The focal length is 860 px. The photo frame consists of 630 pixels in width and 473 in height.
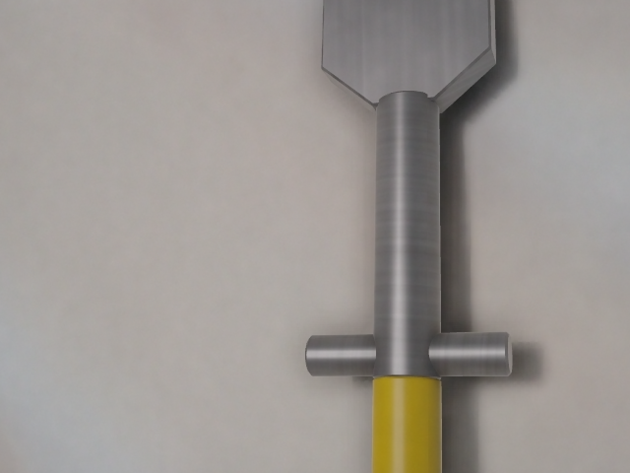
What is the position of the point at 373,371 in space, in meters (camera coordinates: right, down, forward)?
(0.007, 0.016, 0.100)

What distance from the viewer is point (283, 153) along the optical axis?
121 millimetres

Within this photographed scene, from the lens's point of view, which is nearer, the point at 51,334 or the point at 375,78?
the point at 375,78

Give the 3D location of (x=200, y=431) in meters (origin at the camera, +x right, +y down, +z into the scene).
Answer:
(-0.016, 0.027, 0.119)

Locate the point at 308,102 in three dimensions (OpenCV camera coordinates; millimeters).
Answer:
(-1, -19, 121)

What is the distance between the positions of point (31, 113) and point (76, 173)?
1.4cm

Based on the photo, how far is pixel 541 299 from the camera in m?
0.106

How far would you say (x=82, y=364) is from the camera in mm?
128

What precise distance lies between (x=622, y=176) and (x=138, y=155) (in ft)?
0.227

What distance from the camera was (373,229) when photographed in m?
0.115

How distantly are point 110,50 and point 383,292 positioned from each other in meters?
0.063

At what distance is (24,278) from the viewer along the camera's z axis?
0.439 feet

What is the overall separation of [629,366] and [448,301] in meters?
0.023

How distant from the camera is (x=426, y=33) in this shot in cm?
10.8

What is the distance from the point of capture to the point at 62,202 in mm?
133

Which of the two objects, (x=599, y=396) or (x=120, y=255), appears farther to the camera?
(x=120, y=255)

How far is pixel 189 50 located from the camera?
0.129 metres

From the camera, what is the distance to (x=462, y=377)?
0.354 feet

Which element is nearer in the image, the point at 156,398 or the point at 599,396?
the point at 599,396

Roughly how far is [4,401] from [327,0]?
77 millimetres
